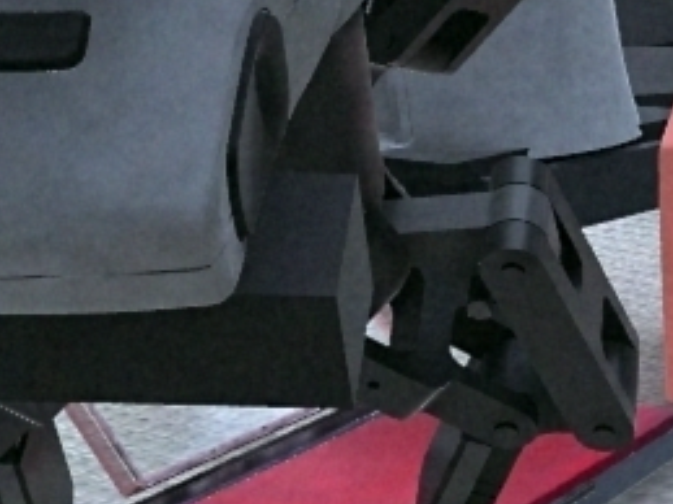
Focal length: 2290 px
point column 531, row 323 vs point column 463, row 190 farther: point column 463, row 190
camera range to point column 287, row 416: 54.6 centimeters
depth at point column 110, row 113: 31.6 centimeters
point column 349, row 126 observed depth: 39.2 centimeters
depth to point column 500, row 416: 44.2 centimeters
